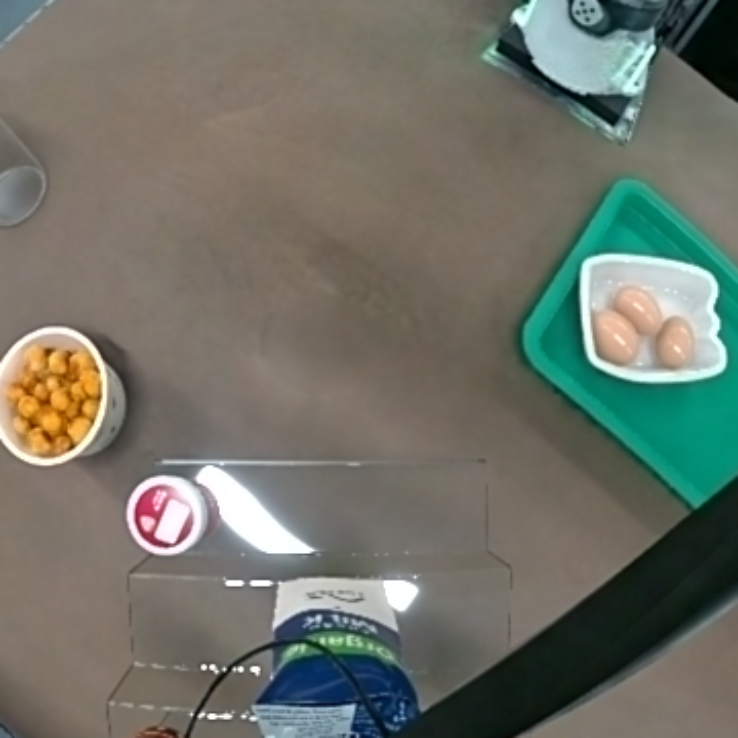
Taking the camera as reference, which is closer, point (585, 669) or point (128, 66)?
point (585, 669)

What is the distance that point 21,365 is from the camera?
16.41 inches

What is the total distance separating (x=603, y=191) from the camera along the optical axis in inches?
21.92

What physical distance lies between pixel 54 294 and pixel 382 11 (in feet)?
1.69

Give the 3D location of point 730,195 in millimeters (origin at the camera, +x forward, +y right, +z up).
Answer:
(579, 469, 230)

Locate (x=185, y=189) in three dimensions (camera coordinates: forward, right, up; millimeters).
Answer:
(518, -185, 186)

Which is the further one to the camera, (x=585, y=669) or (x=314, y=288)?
(x=314, y=288)

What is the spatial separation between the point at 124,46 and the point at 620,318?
2.135 feet

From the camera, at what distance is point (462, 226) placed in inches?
20.90

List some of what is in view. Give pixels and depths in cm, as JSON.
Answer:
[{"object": "egg", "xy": [681, 337], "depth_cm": 47.3}]

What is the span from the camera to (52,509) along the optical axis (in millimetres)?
441

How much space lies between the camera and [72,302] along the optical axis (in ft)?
1.59

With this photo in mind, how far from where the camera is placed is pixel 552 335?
1.670 ft

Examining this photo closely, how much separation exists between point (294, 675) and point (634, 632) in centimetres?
18.9

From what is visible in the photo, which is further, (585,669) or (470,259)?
(470,259)

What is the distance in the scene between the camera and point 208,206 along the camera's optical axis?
1.692 ft

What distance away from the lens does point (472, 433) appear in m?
0.49

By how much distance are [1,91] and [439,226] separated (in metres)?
0.59
